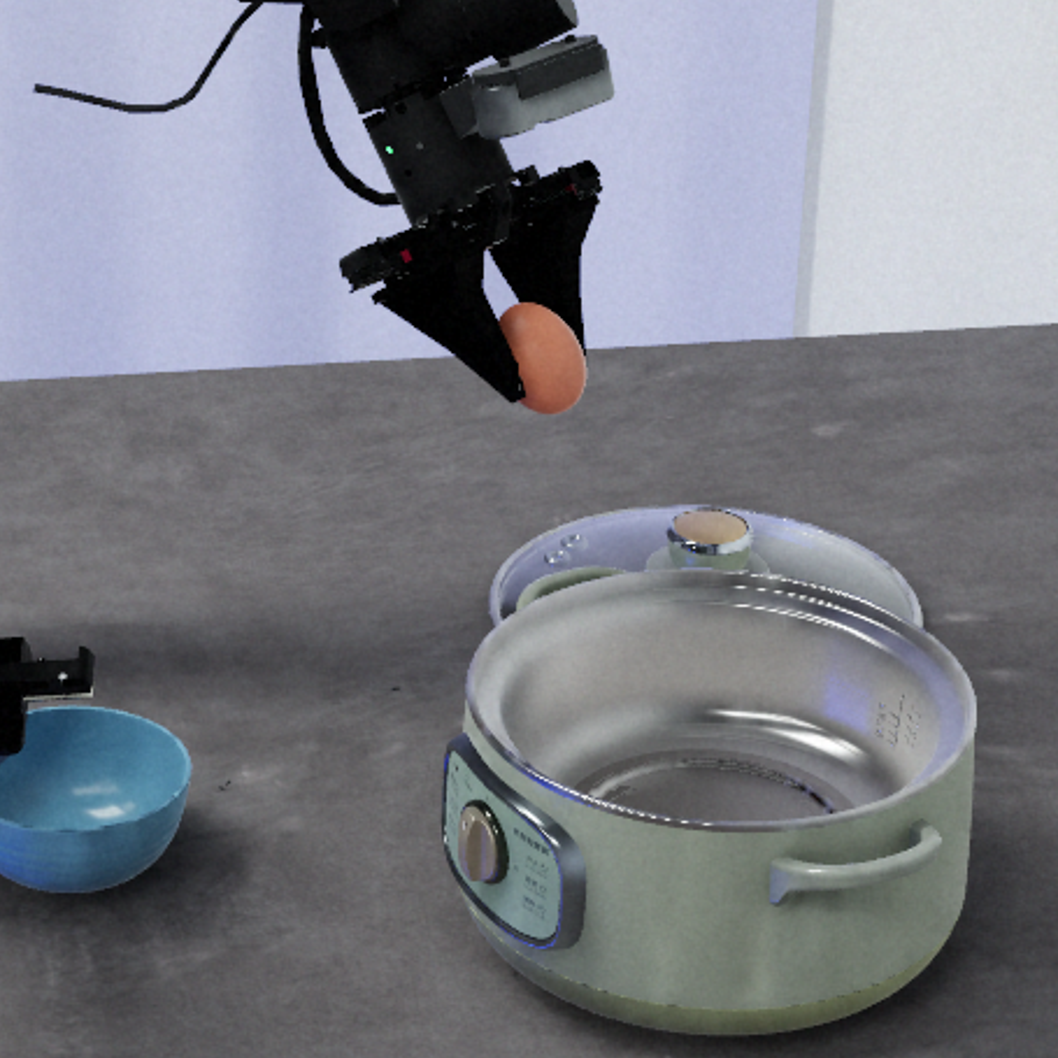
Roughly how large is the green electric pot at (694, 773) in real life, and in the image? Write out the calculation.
True size ≈ 24.7 cm
Edges: (442, 787), (971, 815)
Size in pixels = √((971 − 442)² + (815 − 787)²) = 530 px
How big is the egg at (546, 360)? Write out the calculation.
True size ≈ 5.4 cm
Edges: (531, 302), (560, 411)
Size in pixels = √((560 − 531)² + (411 − 302)²) = 113 px
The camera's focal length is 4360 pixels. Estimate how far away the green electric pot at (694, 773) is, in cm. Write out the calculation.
Depth = focal length × true size / size in pixels = 4360 × 24.7 / 530 = 203.2 cm
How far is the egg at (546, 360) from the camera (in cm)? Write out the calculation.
Depth = focal length × true size / size in pixels = 4360 × 5.4 / 113 = 208.4 cm
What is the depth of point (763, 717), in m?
2.166
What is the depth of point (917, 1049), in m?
2.029
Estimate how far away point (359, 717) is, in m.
2.282
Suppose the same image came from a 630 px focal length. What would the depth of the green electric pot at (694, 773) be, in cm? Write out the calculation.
Depth = focal length × true size / size in pixels = 630 × 24.7 / 530 = 29.4 cm
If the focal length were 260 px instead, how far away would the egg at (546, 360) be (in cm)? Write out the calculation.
Depth = focal length × true size / size in pixels = 260 × 5.4 / 113 = 12.4 cm
